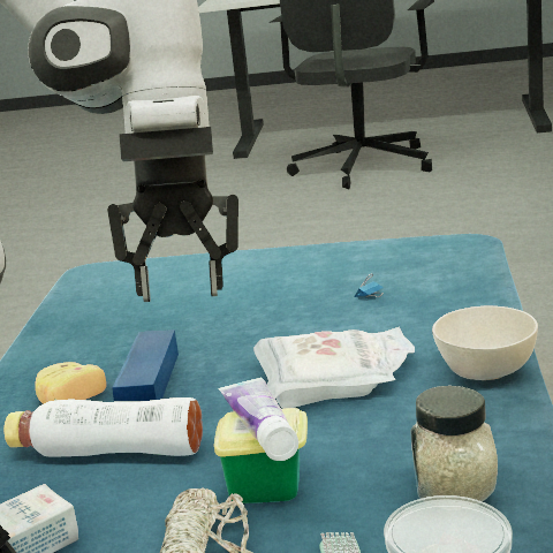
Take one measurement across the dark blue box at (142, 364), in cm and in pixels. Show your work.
Actual size ~ 6.1 cm
Edge pixels: (125, 358), (170, 375)
Apparent size = sqrt((170 - 125)**2 + (375 - 358)**2) = 48 px
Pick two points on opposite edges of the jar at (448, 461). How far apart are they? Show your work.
Actual size ~ 7.5 cm
Edge pixels: (413, 461), (497, 462)
Apparent size = sqrt((497 - 413)**2 + (462 - 461)**2) = 84 px
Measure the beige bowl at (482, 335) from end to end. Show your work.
Actual size ~ 11.0 cm
Edge pixels: (435, 343), (535, 343)
Apparent size = 535 - 435 = 100 px
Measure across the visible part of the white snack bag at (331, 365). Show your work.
Actual size ~ 16.8 cm
Edge pixels: (266, 375), (406, 355)
Apparent size = sqrt((406 - 266)**2 + (375 - 355)**2) = 141 px
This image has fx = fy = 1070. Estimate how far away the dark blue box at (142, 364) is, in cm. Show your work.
Distance from the camera = focal length * actual size / apparent size = 1070 * 6.1 / 48 = 136.0 cm
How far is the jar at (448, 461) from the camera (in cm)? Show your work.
Distance from the camera = focal length * actual size / apparent size = 1070 * 7.5 / 84 = 95.5 cm
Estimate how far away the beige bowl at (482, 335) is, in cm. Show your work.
Distance from the camera = focal length * actual size / apparent size = 1070 * 11.0 / 100 = 117.7 cm
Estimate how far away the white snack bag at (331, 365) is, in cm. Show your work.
Distance from the camera = focal length * actual size / apparent size = 1070 * 16.8 / 141 = 127.5 cm
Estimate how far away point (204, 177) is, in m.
1.104
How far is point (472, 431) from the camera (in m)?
0.985
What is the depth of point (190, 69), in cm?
108.8
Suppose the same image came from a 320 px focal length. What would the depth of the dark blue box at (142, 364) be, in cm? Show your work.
Distance from the camera = focal length * actual size / apparent size = 320 * 6.1 / 48 = 40.7 cm
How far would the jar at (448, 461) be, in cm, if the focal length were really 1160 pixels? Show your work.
Distance from the camera = focal length * actual size / apparent size = 1160 * 7.5 / 84 = 103.6 cm
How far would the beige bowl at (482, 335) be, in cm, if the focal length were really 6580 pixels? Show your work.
Distance from the camera = focal length * actual size / apparent size = 6580 * 11.0 / 100 = 723.8 cm
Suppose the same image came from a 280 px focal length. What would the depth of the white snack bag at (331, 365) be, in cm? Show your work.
Distance from the camera = focal length * actual size / apparent size = 280 * 16.8 / 141 = 33.4 cm
